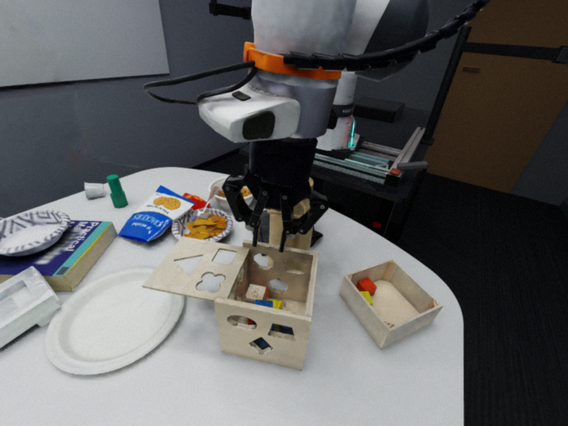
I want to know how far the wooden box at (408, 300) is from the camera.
The depth of the wooden box at (408, 300) is 21.8 inches.

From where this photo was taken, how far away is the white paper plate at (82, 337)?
The white paper plate at (82, 337) has a depth from the camera of 17.9 inches.

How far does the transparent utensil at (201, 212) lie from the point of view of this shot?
The camera sees the transparent utensil at (201, 212) at a depth of 28.6 inches.

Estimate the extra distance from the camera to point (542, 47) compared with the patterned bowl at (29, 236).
Seen from the camera, point (542, 47) lies further off than the patterned bowl at (29, 236) by about 5.9 inches.

